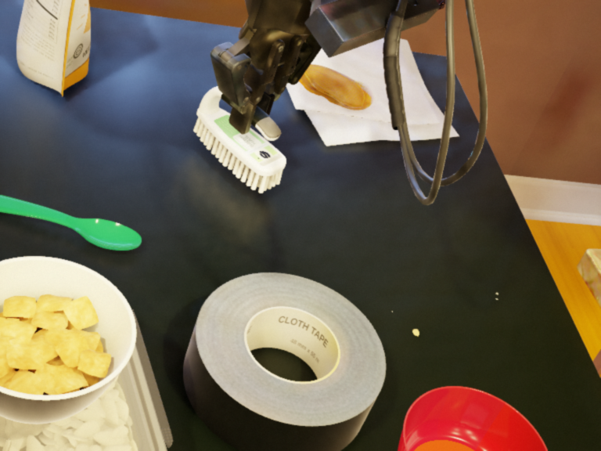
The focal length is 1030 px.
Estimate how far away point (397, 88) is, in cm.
80.4
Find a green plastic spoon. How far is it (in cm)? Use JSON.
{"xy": [98, 228], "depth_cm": 89.9}
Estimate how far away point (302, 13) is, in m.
0.85
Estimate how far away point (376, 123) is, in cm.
113.3
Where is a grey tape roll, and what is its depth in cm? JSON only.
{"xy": [347, 388], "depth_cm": 78.3}
